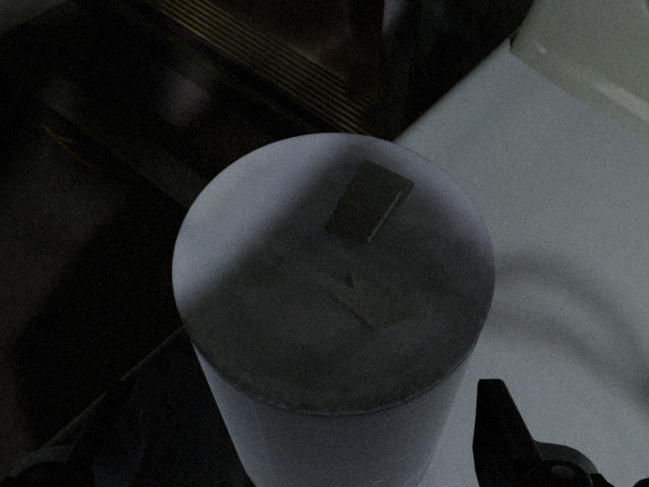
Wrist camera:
Which lies at a shorter distance from the camera: the point at (16, 137) or the white canister at (365, 352)? -> The white canister at (365, 352).
Is the point at (529, 198) more than 0.3 m from where the picture was taken? Reply YES or NO. -> YES.
Between the point at (529, 198) and the point at (511, 423), what's the distance? Answer in m. A rough figure will do. -> 0.22 m.
How far away does the point at (182, 186) sit from the point where this was shot? Answer in m. A rough figure will do. -> 1.46 m.
Checking: how far is the white canister at (365, 352) from the point at (182, 186)? Answer in m. A rough figure will do. -> 1.32 m.
